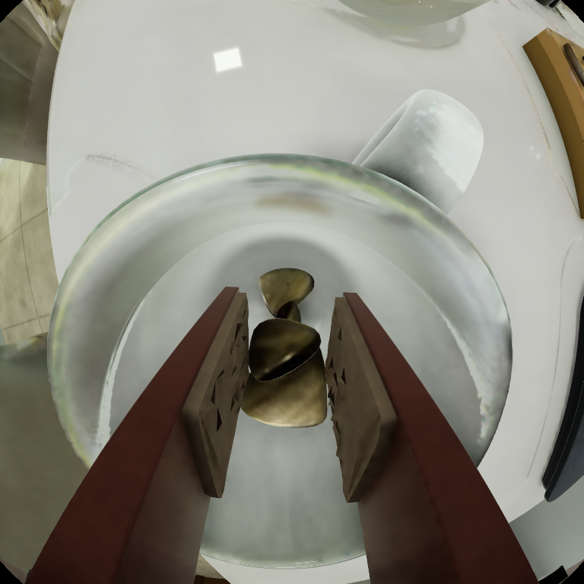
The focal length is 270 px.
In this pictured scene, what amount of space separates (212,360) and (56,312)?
2.6 cm

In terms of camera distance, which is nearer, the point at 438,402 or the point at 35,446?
the point at 438,402

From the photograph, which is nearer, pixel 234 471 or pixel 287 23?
pixel 234 471

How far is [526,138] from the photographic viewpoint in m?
0.121

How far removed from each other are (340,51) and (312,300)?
146 mm

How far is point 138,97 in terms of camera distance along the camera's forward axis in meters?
0.117

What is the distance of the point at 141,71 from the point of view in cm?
11.3

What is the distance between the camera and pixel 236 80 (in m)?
0.117

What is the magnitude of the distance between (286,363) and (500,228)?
0.157 m

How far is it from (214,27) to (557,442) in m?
0.474

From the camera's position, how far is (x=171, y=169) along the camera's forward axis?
12.5 centimetres

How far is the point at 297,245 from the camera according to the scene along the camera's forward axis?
0.115 meters

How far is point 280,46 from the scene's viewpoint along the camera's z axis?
0.372 ft

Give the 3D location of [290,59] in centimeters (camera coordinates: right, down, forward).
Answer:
(-0.1, -13.1, 11.5)

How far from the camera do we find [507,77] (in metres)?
0.112

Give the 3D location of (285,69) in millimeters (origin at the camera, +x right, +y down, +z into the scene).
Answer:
(-4, -123, 116)

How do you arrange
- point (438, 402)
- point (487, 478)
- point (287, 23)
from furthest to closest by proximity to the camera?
point (487, 478) → point (287, 23) → point (438, 402)
